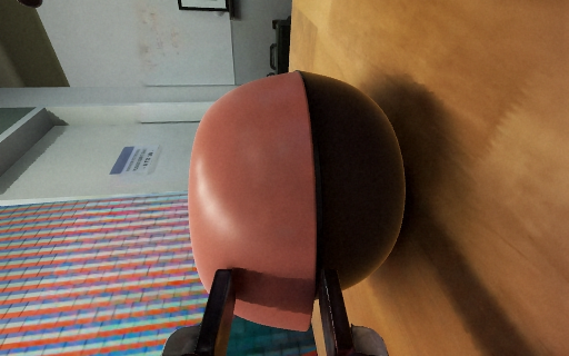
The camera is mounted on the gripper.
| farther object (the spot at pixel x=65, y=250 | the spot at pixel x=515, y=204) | the spot at pixel x=65, y=250 |
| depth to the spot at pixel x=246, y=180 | 12.2 cm |
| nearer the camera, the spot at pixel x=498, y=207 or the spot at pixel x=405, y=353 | the spot at pixel x=498, y=207 |
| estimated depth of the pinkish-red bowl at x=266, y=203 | 11.9 cm |
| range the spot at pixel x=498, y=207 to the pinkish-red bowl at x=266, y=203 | 9.6 cm |
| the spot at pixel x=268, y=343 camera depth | 70.2 cm |
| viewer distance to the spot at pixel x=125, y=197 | 112.5 cm |
